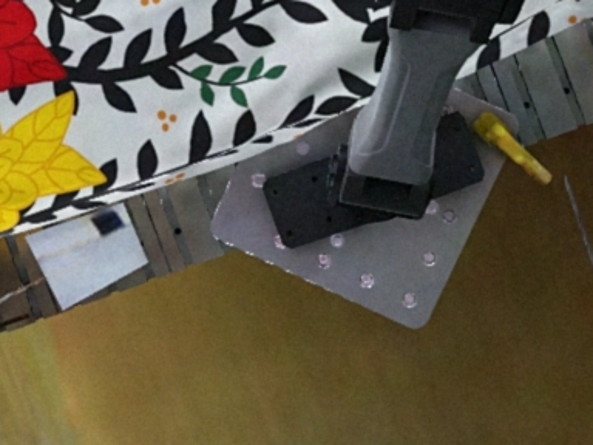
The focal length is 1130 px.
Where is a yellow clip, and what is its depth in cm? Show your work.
Pixel: (491, 122)
Edges: (478, 117), (549, 181)
Span in the image = √((549 - 478)² + (181 - 117)²) = 96 px
Physical span ≈ 8.6 cm
Distance from the camera = focal length · physical span / span in the image = 1130 · 8.6 / 96 = 101.2 cm
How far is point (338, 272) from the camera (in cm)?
108.6
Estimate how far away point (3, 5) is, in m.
1.120
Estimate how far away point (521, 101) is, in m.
1.086
